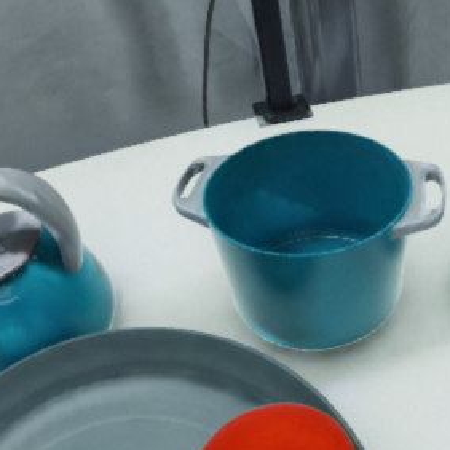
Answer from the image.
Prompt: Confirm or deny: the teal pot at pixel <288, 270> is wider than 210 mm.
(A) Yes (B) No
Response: B

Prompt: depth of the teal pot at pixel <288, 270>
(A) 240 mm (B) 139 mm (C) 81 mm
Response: A

